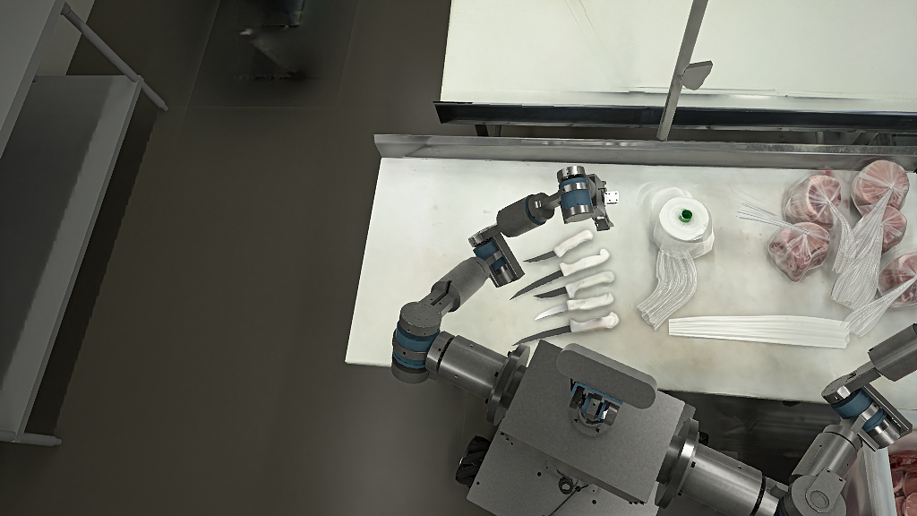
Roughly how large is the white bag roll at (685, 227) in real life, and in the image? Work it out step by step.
Real span: about 15.5 cm
Endpoints: (678, 256), (694, 199)
Span in pixels = sqrt((694 - 678)^2 + (256 - 199)^2) = 59 px
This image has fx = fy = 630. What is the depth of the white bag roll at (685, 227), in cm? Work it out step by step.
Distance from the camera = focal length * real span / span in pixels = 630 * 15.5 / 59 = 165.5 cm
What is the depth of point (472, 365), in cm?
121.0
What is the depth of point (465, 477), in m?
2.245
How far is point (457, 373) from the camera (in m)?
1.218
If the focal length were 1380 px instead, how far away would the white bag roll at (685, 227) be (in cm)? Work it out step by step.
Distance from the camera = focal length * real span / span in pixels = 1380 * 15.5 / 59 = 362.5 cm
